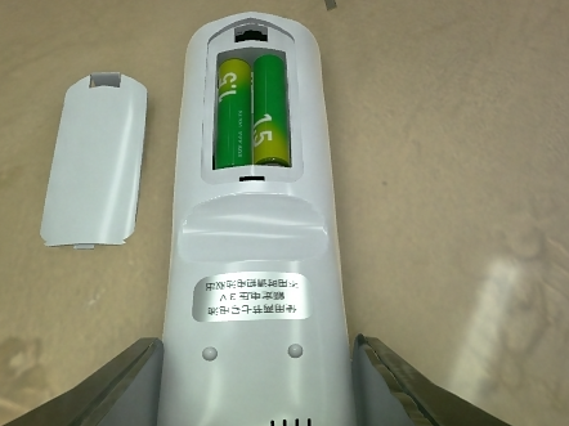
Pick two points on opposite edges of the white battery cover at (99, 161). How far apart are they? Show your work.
Physical size ~ 2.8 cm
Edge pixels: (54, 154), (141, 169)
Apparent size = sqrt((141 - 54)**2 + (169 - 154)**2) = 88 px
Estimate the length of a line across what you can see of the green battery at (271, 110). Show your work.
Physical size ~ 1.0 cm
Edge pixels: (252, 111), (286, 110)
Apparent size = sqrt((286 - 252)**2 + (111 - 110)**2) = 34 px
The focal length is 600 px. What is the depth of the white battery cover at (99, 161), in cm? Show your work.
Depth = focal length * physical size / apparent size = 600 * 2.8 / 88 = 19.1 cm
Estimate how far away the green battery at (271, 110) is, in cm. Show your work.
Depth = focal length * physical size / apparent size = 600 * 1.0 / 34 = 17.6 cm
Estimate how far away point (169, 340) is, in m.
0.139
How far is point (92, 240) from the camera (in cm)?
17.1
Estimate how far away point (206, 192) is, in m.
0.157
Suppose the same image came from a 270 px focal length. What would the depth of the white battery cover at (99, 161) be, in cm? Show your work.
Depth = focal length * physical size / apparent size = 270 * 2.8 / 88 = 8.6 cm
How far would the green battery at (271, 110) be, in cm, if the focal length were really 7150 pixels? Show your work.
Depth = focal length * physical size / apparent size = 7150 * 1.0 / 34 = 210.3 cm
